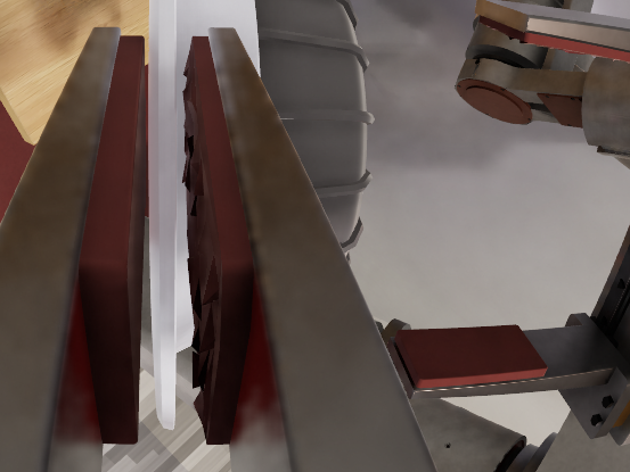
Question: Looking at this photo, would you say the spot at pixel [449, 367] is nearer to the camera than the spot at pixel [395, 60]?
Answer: yes

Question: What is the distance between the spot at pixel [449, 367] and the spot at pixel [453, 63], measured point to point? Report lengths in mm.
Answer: 830 millimeters

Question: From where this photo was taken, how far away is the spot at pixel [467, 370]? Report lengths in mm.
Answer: 158 millimeters

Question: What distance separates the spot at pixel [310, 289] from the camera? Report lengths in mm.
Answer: 35 millimeters

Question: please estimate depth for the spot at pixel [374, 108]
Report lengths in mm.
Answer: 1103 millimeters

